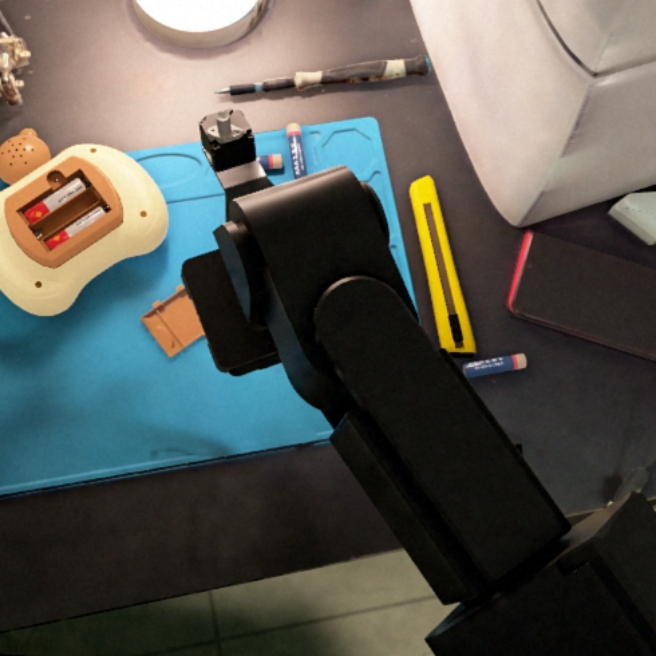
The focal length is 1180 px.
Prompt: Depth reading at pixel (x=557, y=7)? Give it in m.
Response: 0.622 m

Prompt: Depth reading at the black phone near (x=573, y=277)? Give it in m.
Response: 0.832 m

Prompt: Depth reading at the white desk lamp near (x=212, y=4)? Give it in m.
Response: 0.861 m

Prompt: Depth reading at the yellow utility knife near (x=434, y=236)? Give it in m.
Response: 0.837 m

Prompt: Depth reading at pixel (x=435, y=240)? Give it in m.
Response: 0.836 m

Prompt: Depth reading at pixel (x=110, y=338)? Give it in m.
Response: 0.814 m

